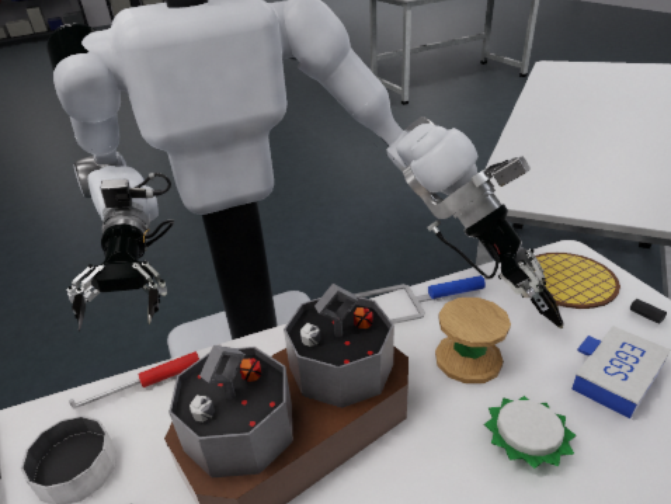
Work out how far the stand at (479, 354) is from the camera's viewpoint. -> I'd estimate 0.745 metres.
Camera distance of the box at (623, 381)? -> Somewhere near 0.693 metres.
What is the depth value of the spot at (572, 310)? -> 0.864 metres or so.
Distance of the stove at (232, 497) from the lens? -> Maybe 0.533 metres.
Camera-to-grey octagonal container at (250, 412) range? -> It's about 0.554 metres away.
